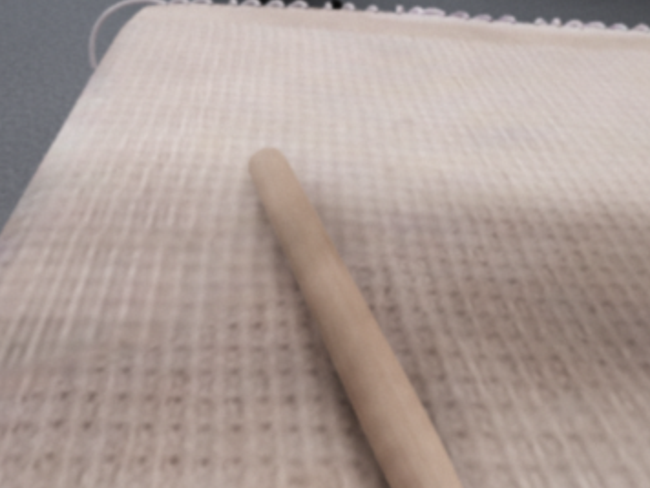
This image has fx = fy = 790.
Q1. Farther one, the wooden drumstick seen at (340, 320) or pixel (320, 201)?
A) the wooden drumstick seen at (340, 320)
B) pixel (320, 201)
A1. B) pixel (320, 201)

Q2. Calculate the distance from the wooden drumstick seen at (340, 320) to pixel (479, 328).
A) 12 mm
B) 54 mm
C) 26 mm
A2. B) 54 mm

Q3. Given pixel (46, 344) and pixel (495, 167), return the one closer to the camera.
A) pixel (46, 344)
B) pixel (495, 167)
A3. A) pixel (46, 344)

